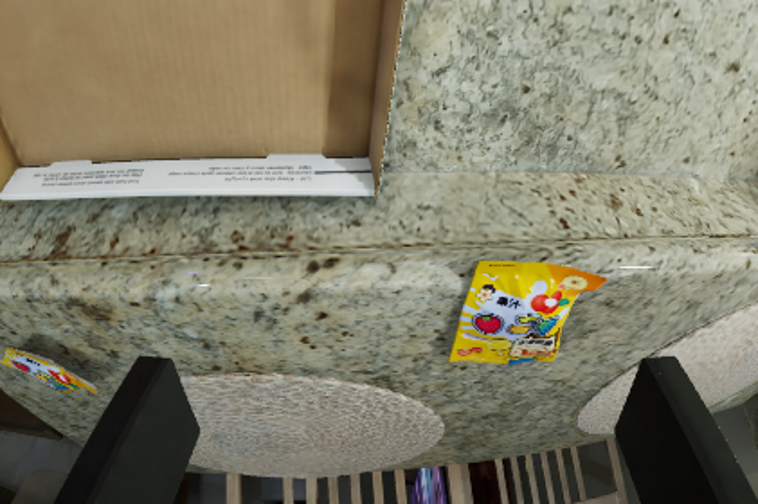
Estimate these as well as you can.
For the fingers to point right at the multicoloured sachet at 33,368, the wrist-cam view says move down.
For the fingers to point right at the spot at pixel 2,135, the wrist-cam view says move up.
The straight-line distance between the gripper tips and the yellow sachet at 521,315 is 22.1 centimeters.
Measured left/right from the fingertips, the multicoloured sachet at 33,368 sits 32.4 centimeters to the left.
The left-right offset of the spot at pixel 2,135 with respect to the end effector is 33.6 centimeters to the left.
The side of the gripper that the spot at pixel 573,182 is on is the right.
Laterally, the spot at pixel 407,278 lies away from the gripper tips by 0.1 centimeters to the left.
